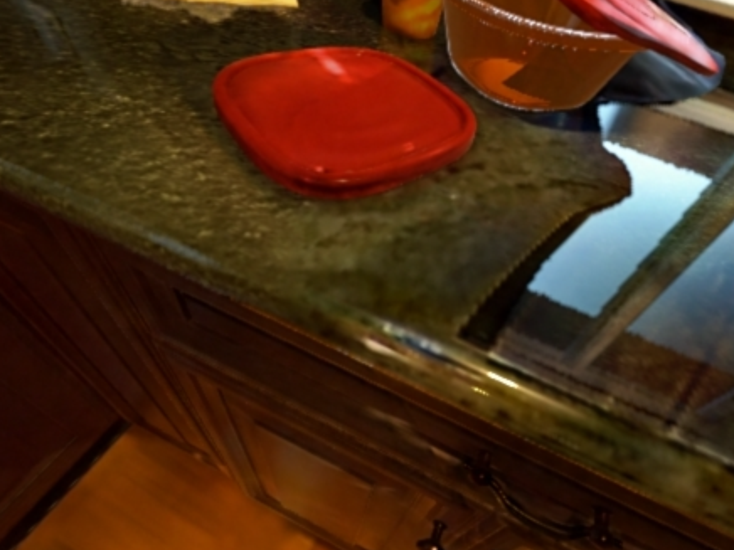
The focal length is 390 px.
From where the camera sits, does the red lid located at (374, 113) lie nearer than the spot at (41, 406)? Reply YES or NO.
YES

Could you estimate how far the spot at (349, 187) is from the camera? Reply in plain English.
The spot at (349, 187) has a depth from the camera of 209 millimeters.

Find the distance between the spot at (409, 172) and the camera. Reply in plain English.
Measured from the camera, the spot at (409, 172) is 221 millimeters away.

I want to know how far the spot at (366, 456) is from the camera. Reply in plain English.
The spot at (366, 456) sits 369 millimeters from the camera.

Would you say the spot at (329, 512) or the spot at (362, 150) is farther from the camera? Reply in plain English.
In terms of distance to the camera, between the spot at (329, 512) and the spot at (362, 150) the larger belongs to the spot at (329, 512).

